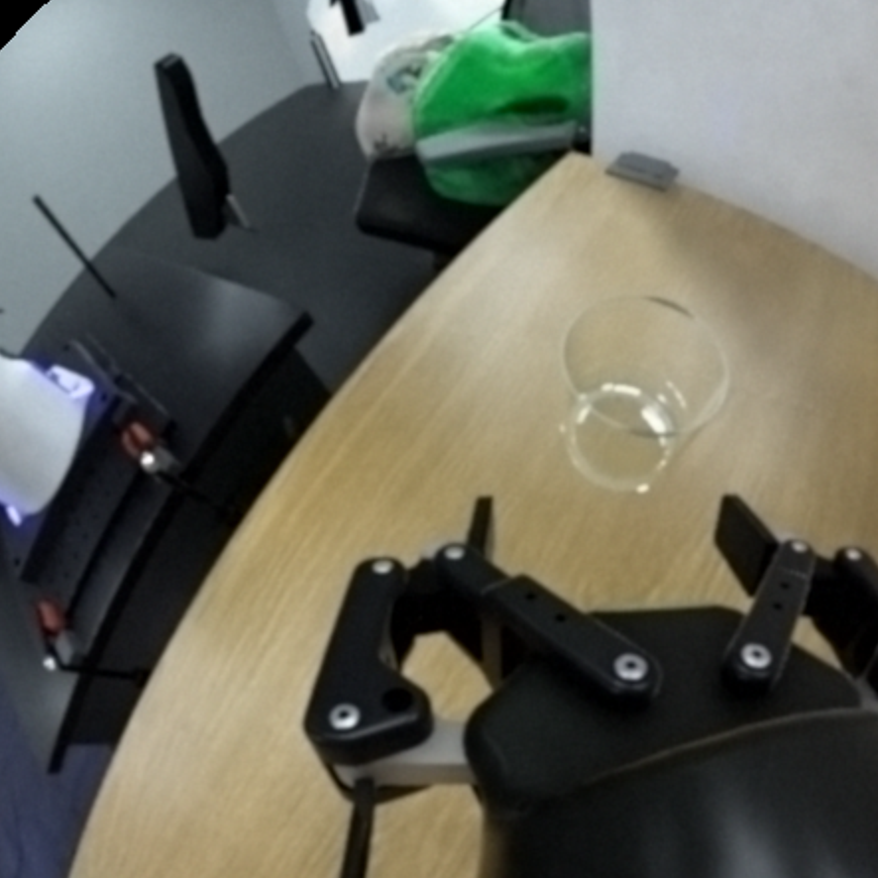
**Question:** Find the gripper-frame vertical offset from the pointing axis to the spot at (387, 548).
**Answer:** Down by 0.070 meters.

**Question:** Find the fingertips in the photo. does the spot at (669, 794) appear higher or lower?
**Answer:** Lower.

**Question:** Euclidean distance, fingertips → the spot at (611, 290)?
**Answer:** Roughly 0.225 meters.

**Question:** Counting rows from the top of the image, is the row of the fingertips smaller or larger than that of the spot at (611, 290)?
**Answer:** Larger.

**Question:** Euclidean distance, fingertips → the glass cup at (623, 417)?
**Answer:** Roughly 0.118 meters.

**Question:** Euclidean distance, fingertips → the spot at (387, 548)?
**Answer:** Roughly 0.149 meters.

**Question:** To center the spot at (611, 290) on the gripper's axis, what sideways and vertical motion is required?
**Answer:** Right by 0.036 meters; up by 0.084 meters.

